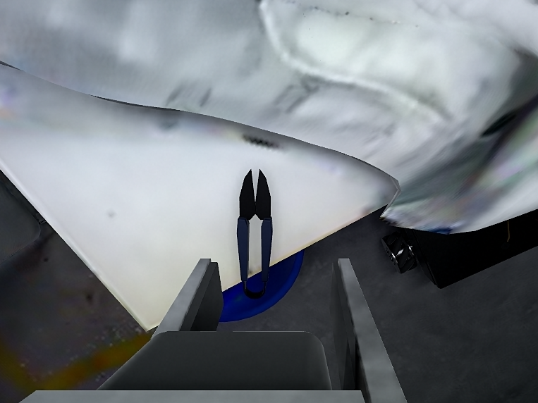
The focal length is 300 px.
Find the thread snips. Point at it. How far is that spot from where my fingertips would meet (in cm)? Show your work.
Where the fingertips would meet: pixel (275, 284), depth ≈ 12.2 cm
Thread snips: pixel (262, 201), depth ≈ 22.8 cm
Ahead = object depth − fingertip depth = 22.8 − 12.2 = 10.6 cm
Right of the fingertips ≈ -1.7 cm
Down from the fingertips ≈ -4.3 cm
Distance = √(ahead² + right² + down²) = √(10.6² + (-1.7)² + (-4.3)²) = 11.6 cm
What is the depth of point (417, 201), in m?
0.217
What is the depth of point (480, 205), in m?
0.220
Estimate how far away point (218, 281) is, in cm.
11.8
